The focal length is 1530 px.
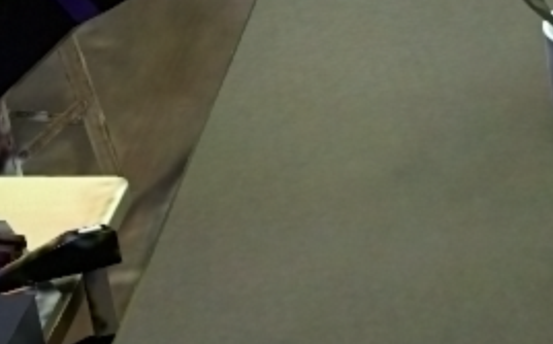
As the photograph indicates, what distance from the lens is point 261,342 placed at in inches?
34.66

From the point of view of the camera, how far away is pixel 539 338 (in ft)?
2.795

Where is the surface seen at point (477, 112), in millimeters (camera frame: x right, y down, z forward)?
(146, -43, 1103)

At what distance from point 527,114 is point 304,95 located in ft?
0.569

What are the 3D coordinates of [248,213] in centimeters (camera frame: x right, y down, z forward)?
(-1.8, 2.7, 101.2)

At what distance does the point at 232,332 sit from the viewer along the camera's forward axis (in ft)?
2.930

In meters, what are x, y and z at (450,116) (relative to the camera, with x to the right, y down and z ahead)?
(0.126, -0.040, 1.102)

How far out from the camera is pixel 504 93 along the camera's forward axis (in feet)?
3.689

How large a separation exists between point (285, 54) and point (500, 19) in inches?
7.06

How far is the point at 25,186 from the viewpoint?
1228 mm

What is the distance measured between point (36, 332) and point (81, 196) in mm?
256

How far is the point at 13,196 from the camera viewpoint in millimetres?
1215

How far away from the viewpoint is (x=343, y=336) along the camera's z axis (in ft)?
2.874

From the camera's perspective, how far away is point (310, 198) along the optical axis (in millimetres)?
1020

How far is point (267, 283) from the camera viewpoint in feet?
3.067
